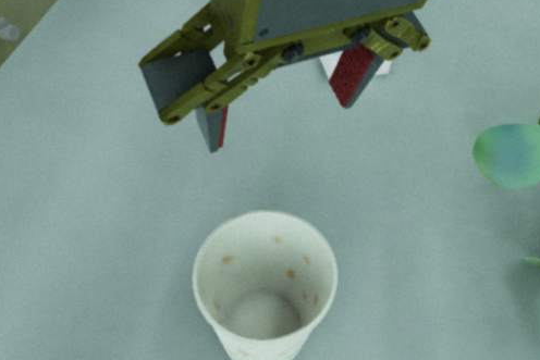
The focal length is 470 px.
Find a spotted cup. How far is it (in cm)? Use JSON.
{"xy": [266, 262], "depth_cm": 30.6}
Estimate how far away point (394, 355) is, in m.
0.313
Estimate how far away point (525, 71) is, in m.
0.527
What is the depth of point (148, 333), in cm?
30.8
